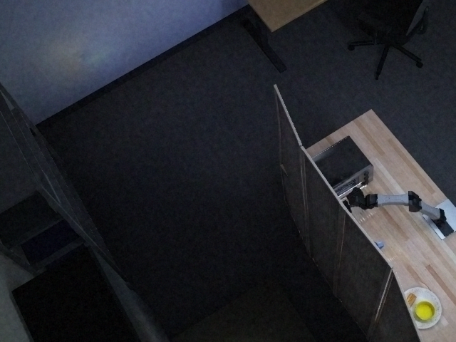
How wide does the yellow dish located at (422, 308) measure? Tell me briefly.
I'd put it at 0.4 ft.
Need depth of the yellow dish located at (422, 308) from the camera. Tell me briefly.
About 13.6 ft from the camera.
